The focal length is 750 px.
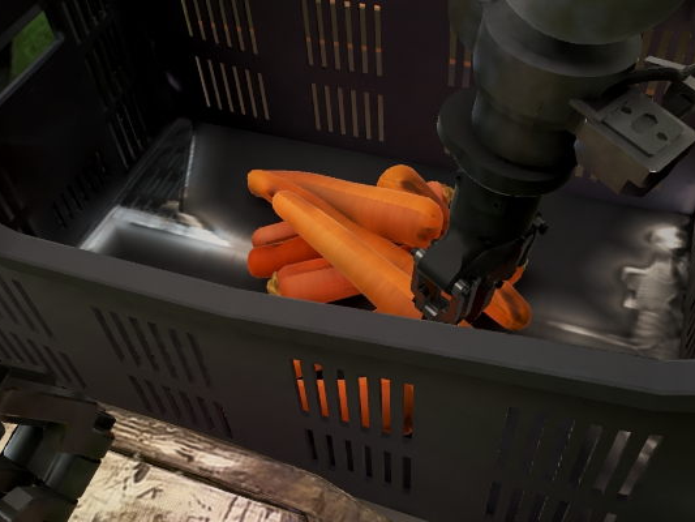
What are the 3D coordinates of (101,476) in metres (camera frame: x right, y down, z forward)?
(-0.120, 0.105, 0.368)

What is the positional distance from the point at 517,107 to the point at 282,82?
43.2 cm

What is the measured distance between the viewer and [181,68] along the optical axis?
77.8 cm

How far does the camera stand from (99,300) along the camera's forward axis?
1.507 ft

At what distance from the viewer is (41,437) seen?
182 mm

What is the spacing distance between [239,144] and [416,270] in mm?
396

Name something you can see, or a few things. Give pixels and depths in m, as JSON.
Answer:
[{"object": "orange carrot", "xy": [316, 232], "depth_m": 0.590}]

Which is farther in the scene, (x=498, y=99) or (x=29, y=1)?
(x=29, y=1)

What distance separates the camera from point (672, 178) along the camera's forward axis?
2.185 ft

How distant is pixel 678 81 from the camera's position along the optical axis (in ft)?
1.197

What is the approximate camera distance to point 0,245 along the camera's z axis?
0.442 metres

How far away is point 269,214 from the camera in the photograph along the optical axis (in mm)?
730

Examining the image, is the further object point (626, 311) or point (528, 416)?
point (626, 311)

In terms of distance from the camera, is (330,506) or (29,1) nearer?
(330,506)

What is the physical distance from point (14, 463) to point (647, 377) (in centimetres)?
25.6

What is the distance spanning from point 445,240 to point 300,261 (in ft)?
0.760

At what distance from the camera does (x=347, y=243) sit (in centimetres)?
57.8

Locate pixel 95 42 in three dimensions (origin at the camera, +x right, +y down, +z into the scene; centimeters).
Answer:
(-22.5, -19.5, 67.7)
